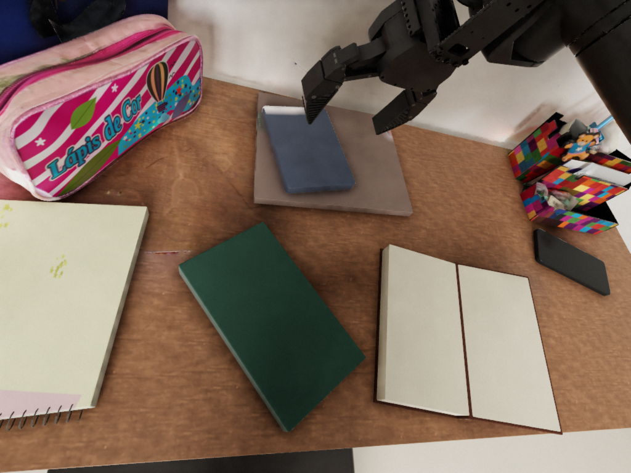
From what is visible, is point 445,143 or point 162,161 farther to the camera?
point 445,143

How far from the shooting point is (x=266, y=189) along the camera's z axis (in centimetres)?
42.9

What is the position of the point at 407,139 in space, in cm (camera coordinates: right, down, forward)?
(16.6, -17.6, 59.0)

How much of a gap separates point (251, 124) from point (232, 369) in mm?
345

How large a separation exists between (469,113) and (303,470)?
791 mm

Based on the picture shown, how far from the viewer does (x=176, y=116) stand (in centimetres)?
43.3

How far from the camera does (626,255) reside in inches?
24.82

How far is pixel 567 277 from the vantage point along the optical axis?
1.788 feet

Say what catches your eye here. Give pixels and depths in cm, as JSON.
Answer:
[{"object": "pink pencil case", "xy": [124, 87], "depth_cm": 32.4}, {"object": "green ledger", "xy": [320, 350], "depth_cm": 34.0}, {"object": "blue-grey rectangular slab", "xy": [324, 164], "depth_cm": 46.3}, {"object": "black phone", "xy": [567, 256], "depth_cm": 55.9}, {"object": "low multicolour desk organizer", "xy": [612, 181], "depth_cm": 58.8}]

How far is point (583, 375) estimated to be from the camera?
1.515 ft

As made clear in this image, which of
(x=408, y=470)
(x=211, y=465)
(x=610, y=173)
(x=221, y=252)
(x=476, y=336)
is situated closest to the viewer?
(x=221, y=252)

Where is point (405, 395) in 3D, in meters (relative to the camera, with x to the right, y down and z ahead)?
(0.096, 0.170, 0.347)

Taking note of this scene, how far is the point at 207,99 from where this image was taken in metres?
0.488

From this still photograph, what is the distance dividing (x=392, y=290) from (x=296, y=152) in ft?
0.750

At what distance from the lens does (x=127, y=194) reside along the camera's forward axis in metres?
0.380

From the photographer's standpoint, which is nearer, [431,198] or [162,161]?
[162,161]

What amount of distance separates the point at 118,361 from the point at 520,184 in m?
0.704

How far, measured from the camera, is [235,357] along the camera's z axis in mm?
331
